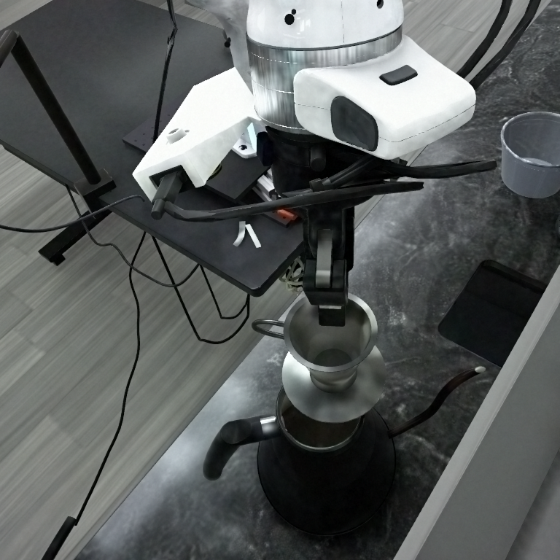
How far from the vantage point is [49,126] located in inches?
49.22

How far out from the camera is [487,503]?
15.0 centimetres

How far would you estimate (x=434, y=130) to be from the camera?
0.27 meters

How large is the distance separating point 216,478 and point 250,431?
11.2cm

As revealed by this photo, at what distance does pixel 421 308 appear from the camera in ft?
2.34

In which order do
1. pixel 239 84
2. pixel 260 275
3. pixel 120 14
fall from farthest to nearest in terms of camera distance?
pixel 120 14, pixel 260 275, pixel 239 84

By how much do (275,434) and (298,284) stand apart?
553mm

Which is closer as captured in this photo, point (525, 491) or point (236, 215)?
point (525, 491)

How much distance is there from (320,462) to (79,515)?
555 mm

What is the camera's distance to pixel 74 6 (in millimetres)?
1585

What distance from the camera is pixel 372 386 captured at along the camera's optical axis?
46.3 cm

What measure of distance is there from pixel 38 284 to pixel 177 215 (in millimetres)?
1870

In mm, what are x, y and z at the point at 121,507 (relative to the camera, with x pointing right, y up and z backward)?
(-178, -255, -606)

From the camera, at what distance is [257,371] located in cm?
68.6

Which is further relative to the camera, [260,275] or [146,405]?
[146,405]

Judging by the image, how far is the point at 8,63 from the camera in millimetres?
1433

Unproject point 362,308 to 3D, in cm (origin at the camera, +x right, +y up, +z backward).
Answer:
(6.4, -2.2, -42.2)
